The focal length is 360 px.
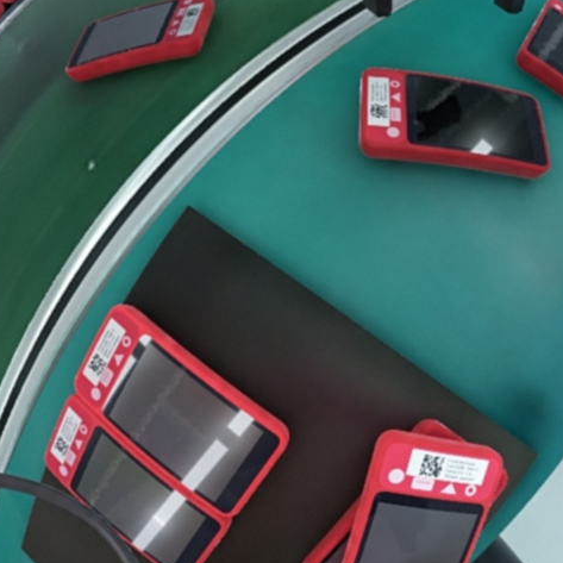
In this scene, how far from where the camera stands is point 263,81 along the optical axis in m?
0.222

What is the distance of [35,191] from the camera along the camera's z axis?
244 millimetres

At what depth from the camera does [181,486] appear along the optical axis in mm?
169

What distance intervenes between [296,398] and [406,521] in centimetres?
8.6

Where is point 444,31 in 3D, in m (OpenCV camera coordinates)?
(0.115, -0.203, 0.221)

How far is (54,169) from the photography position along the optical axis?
0.800 feet

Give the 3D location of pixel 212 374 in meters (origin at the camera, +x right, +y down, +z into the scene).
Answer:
(-0.036, 0.047, 0.182)

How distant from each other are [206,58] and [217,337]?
20.2 cm

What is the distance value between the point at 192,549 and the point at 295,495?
7.0 cm

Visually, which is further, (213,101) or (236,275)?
(213,101)

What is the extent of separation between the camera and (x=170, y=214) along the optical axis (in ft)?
0.734

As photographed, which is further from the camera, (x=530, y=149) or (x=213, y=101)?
(x=213, y=101)

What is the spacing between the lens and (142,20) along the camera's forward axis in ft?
0.758

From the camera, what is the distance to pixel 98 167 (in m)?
0.236

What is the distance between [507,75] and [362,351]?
23.4cm

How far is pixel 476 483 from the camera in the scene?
129mm

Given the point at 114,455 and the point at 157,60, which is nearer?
the point at 114,455
